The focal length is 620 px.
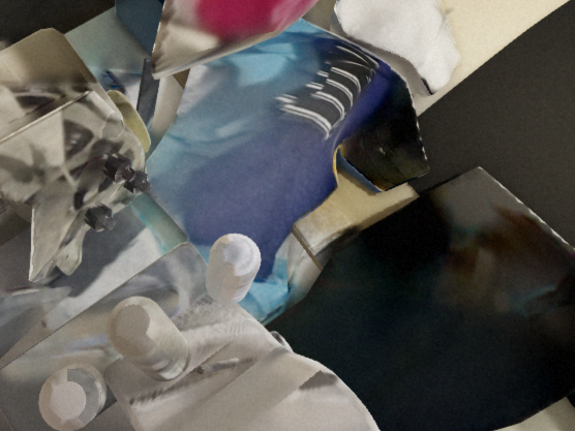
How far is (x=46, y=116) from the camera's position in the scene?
21.11 inches

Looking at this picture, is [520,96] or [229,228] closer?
[229,228]

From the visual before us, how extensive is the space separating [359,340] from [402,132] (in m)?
0.255

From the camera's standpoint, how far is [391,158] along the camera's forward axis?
0.776 metres

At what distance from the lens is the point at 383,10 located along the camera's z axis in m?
0.785

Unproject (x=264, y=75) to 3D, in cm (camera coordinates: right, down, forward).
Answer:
(-3.0, -16.3, 71.7)

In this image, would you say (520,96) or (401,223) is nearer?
(401,223)

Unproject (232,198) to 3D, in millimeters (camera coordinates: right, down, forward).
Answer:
(-64, -19, 685)

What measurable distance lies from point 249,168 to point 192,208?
0.077 meters

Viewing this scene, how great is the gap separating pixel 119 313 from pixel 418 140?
482 millimetres

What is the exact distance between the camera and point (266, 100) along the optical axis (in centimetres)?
70.5

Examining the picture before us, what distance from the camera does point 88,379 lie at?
415 millimetres

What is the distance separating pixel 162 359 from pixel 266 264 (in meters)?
0.277

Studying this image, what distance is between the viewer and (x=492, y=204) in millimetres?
781

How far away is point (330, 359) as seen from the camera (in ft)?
2.256

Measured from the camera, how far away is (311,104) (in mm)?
699

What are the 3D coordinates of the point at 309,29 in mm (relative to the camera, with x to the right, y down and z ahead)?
(24, -231, 769)

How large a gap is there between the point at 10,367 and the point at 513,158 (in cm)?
64.0

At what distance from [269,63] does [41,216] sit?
12.69 inches

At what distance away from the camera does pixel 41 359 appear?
0.512m
